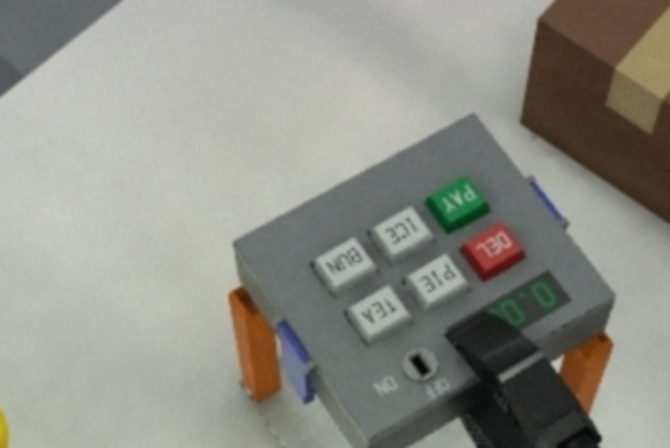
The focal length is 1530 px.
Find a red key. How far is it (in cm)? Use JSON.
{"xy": [481, 249], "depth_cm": 81.2}
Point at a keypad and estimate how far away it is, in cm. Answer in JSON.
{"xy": [373, 403], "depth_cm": 78.2}
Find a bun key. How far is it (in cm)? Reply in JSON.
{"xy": [348, 274], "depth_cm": 80.4}
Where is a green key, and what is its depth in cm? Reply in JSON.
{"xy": [458, 198], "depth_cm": 82.4}
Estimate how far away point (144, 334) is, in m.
1.01
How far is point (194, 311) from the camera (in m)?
1.02
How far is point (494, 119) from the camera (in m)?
1.08
